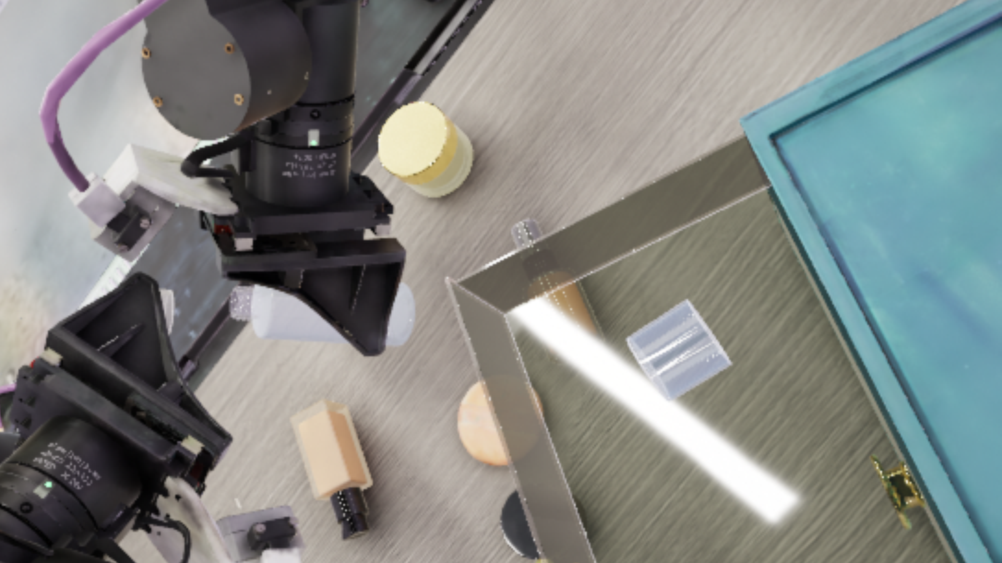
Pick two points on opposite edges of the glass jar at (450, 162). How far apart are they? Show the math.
True size ≈ 5.0 cm
Opposite edges: (424, 195), (470, 140)
Apparent size = √((470 − 424)² + (195 − 140)²) = 72 px
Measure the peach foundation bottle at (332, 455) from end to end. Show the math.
True size ≈ 6.3 cm
Opposite edges: (315, 404), (343, 489)
Apparent size = √((343 − 315)² + (489 − 404)²) = 89 px
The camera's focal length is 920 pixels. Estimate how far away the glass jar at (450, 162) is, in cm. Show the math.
Distance from the camera = focal length × true size / apparent size = 920 × 5.0 / 72 = 63.9 cm
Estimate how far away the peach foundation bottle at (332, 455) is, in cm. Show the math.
Distance from the camera = focal length × true size / apparent size = 920 × 6.3 / 89 = 65.1 cm
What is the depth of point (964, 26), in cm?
37.5
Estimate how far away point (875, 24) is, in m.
0.55
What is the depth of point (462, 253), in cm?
65.4
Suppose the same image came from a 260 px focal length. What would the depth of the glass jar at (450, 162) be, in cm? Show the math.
Distance from the camera = focal length × true size / apparent size = 260 × 5.0 / 72 = 18.1 cm
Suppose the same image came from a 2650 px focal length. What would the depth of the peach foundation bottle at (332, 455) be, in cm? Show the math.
Distance from the camera = focal length × true size / apparent size = 2650 × 6.3 / 89 = 187.6 cm
